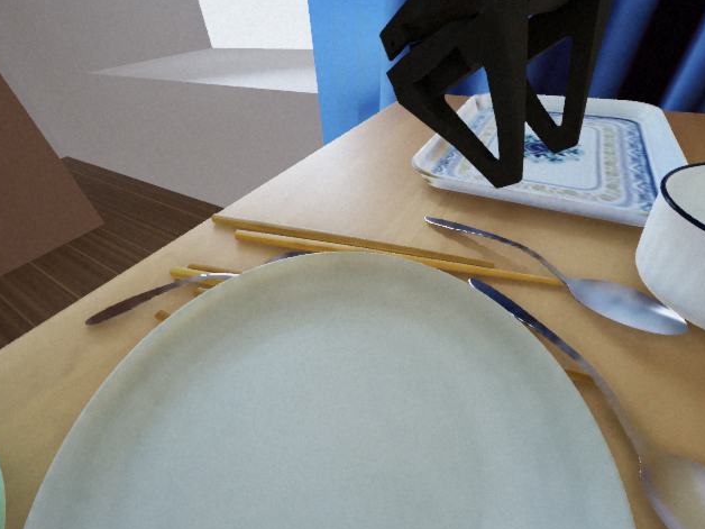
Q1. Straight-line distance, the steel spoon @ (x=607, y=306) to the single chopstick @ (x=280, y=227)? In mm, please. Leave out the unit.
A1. 232

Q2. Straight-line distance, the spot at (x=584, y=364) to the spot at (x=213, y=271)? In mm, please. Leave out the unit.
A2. 225

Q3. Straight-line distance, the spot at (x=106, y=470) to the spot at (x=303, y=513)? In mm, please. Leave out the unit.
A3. 80

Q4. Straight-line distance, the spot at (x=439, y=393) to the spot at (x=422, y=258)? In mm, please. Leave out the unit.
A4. 101

